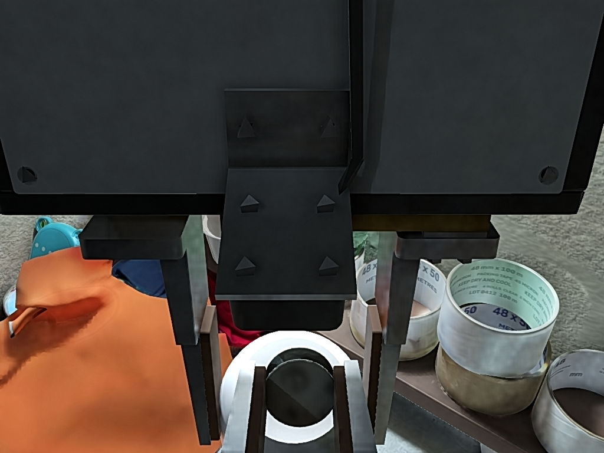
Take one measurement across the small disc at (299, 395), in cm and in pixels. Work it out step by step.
True size: about 2.2 cm
Edge pixels: (299, 347), (299, 427)
Apparent size = 427 - 347 = 80 px
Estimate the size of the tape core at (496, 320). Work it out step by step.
True size: about 9.2 cm
Edge pixels: (486, 375), (509, 260)
Apparent size = sqrt((509 - 486)^2 + (375 - 260)^2) = 117 px
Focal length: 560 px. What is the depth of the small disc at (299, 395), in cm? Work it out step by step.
Depth = focal length * true size / apparent size = 560 * 2.2 / 80 = 15.4 cm
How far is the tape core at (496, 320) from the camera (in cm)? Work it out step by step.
Depth = focal length * true size / apparent size = 560 * 9.2 / 117 = 44.0 cm
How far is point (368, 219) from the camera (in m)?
0.142
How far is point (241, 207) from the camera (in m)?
0.118
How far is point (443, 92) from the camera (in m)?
0.122
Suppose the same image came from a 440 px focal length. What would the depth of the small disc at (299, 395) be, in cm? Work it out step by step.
Depth = focal length * true size / apparent size = 440 * 2.2 / 80 = 12.1 cm
